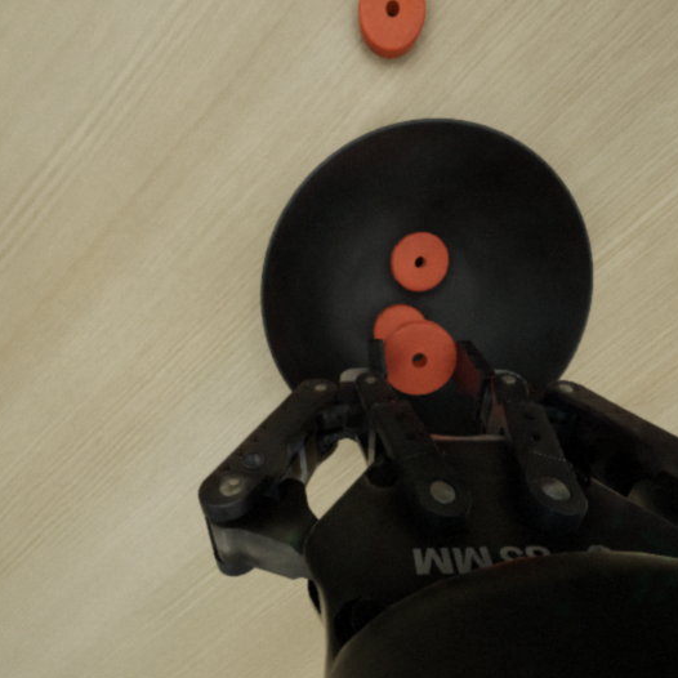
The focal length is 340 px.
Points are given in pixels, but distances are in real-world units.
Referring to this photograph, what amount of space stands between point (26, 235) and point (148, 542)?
0.254 metres

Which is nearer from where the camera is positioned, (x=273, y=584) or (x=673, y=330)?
(x=673, y=330)

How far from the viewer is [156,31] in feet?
0.692

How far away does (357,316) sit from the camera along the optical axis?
0.239m

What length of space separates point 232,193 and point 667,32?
27.6 cm

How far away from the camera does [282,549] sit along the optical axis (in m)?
0.072

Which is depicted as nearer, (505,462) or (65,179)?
(505,462)

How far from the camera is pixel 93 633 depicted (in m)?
0.323

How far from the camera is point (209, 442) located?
271 millimetres

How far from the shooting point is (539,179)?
0.538 feet

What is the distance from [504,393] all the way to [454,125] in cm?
12.2

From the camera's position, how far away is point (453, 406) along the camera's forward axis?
0.220 m

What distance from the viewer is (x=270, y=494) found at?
0.084 m

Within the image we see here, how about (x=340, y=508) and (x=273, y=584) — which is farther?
(x=273, y=584)

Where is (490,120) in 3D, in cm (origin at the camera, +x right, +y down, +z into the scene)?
(9.4, -13.4, 21.2)

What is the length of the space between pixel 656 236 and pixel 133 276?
359mm

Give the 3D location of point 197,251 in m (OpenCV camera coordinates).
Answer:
(-0.093, -0.057, 0.237)
